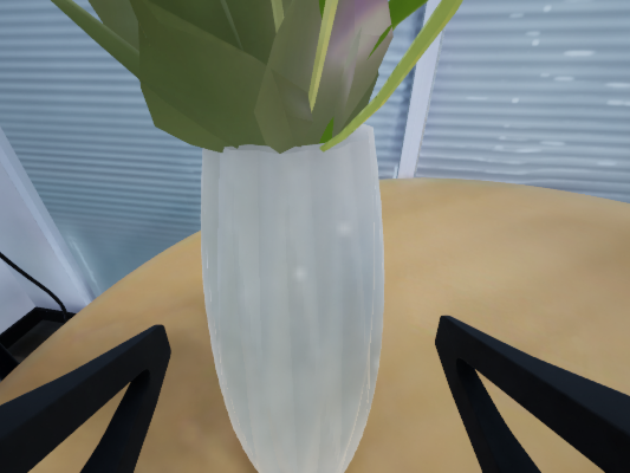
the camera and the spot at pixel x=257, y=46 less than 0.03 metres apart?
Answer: Nope
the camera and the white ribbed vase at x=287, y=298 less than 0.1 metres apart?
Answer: Yep
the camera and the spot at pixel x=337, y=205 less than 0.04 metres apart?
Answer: Nope
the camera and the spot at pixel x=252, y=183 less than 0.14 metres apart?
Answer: Yep
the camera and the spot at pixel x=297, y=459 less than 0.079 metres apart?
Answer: Nope
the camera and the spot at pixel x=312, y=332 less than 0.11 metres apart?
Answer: Yep
